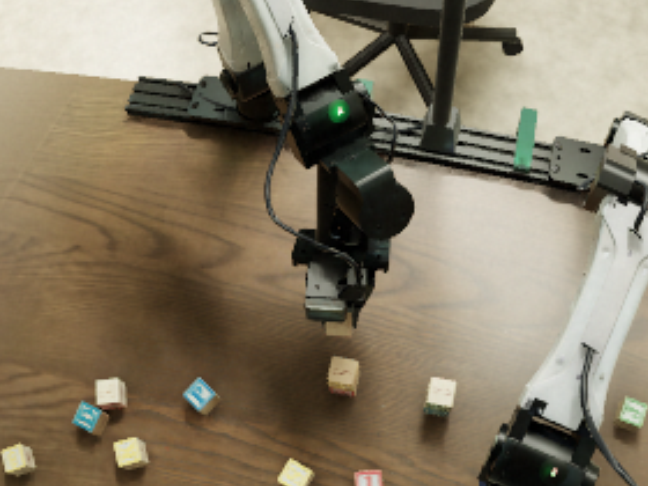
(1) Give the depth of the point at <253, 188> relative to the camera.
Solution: About 103.6 centimetres
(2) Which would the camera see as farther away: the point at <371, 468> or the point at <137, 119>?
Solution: The point at <137, 119>
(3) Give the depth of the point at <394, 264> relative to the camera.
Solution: About 97.4 centimetres
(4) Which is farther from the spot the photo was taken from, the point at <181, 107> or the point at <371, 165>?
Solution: The point at <181, 107>
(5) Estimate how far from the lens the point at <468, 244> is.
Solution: About 97.7 centimetres
